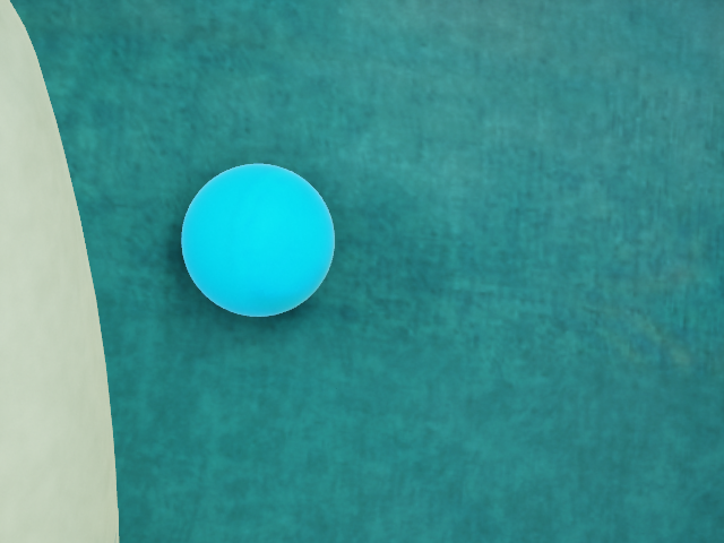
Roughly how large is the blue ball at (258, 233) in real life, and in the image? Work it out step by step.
Actual size ≈ 6.1 cm
Endpoints: (258, 164), (258, 316)
Size in the image = 316 − 164 = 152 px
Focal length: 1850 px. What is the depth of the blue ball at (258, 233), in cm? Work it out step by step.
Distance from the camera = focal length × actual size ÷ size in the image = 1850 × 6.1 ÷ 152 = 74.2 cm
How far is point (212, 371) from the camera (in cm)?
77.6
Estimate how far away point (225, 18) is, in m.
0.794
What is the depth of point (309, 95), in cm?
79.1
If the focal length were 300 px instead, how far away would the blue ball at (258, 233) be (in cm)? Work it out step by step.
Distance from the camera = focal length × actual size ÷ size in the image = 300 × 6.1 ÷ 152 = 12.0 cm
